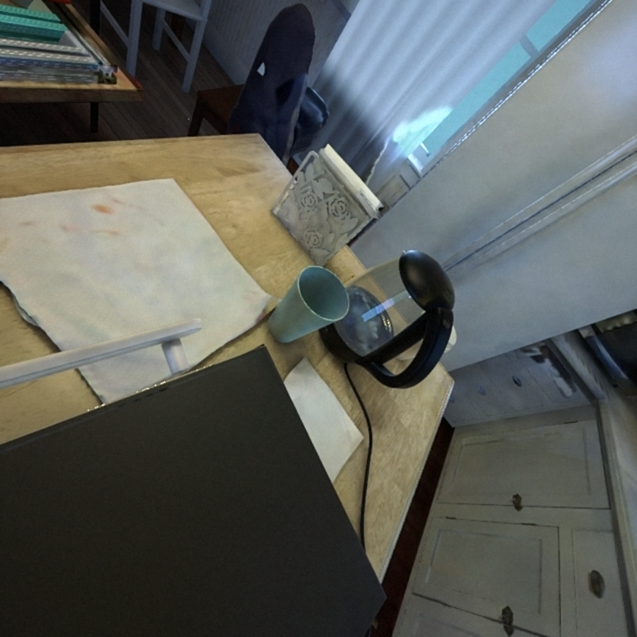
Input: Need to know the nearer one: the glass electric kettle @ (410, 303) or the chair @ (269, 90).
a: the glass electric kettle b: the chair
Output: a
Input: Which of point (276, 561) and the teal cup @ (292, 315) is the camera farther from?
a: the teal cup @ (292, 315) b: point (276, 561)
Output: a
Input: What depth would a depth sensor at the camera report for the napkin holder @ (351, 223)?
a: 34.7 cm b: 54.4 cm
Output: b
Input: Give me the depth of point (66, 112).
a: 246.2 cm b: 145.1 cm
Output: b
Input: what is distance of point (49, 121) to the camera
a: 79.0 cm b: 138.2 cm c: 241.6 cm d: 422.6 cm
Output: b
